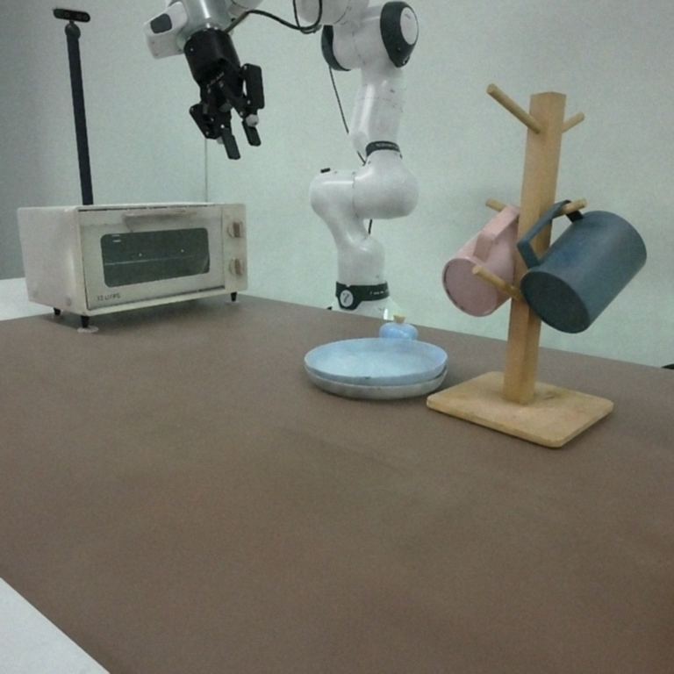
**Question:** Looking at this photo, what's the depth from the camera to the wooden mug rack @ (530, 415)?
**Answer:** 24.1 inches

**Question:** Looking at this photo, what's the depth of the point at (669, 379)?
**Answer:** 30.7 inches

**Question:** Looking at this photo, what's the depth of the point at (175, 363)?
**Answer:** 31.4 inches

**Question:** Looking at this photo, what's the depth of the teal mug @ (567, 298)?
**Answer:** 21.7 inches

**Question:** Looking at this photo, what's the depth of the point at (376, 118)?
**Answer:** 48.1 inches

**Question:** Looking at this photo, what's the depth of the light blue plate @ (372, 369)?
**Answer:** 29.0 inches

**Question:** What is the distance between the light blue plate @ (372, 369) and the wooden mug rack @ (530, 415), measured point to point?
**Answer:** 8.2 inches

